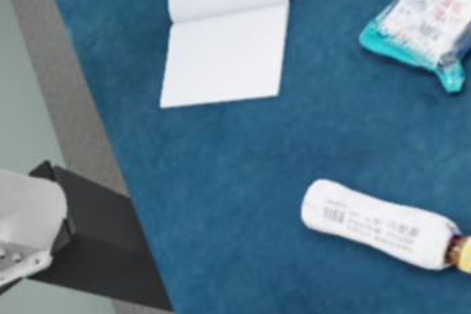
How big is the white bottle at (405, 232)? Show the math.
True size ≈ 20.0 cm
Opposite edges: (304, 199), (462, 251)
Apparent size = sqrt((462 - 304)^2 + (251 - 199)^2) = 166 px
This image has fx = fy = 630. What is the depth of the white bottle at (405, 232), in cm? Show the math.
Distance = focal length * true size / apparent size = 630 * 20.0 / 166 = 75.9 cm
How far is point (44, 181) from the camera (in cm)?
104.9
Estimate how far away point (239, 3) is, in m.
0.98
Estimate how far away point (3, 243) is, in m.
0.97
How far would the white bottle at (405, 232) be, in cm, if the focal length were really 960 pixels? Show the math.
Distance = focal length * true size / apparent size = 960 * 20.0 / 166 = 115.7 cm
